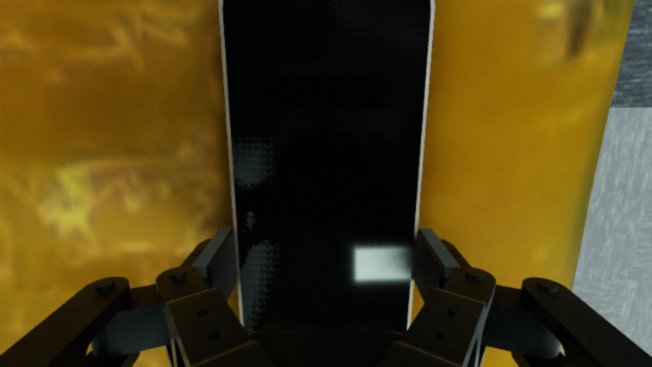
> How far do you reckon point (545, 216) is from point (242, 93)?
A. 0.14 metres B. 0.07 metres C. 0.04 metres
A
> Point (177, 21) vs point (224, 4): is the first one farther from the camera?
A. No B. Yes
B
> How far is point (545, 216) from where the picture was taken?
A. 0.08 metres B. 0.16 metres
B
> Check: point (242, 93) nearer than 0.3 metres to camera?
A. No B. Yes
B
